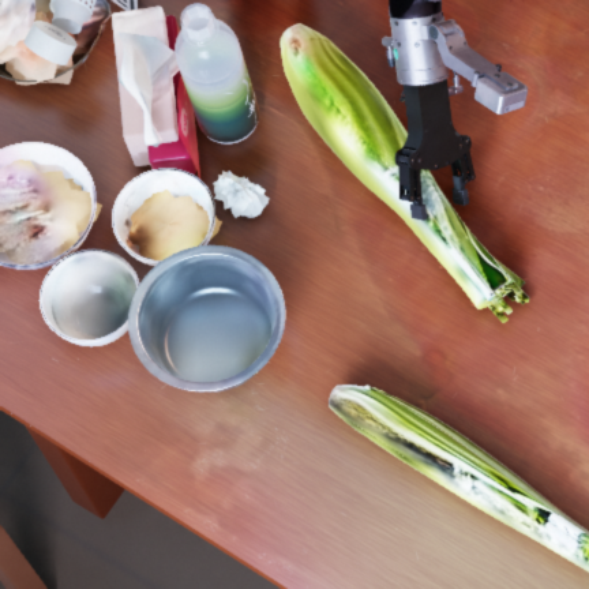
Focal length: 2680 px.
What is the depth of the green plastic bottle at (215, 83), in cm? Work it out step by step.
True size: about 6.9 cm
Opposite edges: (188, 93), (248, 73)
Size in pixels = sqrt((248 - 188)^2 + (93 - 73)^2) = 63 px
Distance from the camera = focal length * true size / size in pixels = 2680 * 6.9 / 63 = 293.5 cm
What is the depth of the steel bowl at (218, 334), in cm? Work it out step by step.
True size: about 17.0 cm
Opposite edges: (128, 319), (285, 319)
Size in pixels = 285 - 128 = 157 px
Distance from the camera = focal length * true size / size in pixels = 2680 * 17.0 / 157 = 290.2 cm
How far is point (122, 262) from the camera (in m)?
2.918
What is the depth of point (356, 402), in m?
2.852
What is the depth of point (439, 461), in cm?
282.6
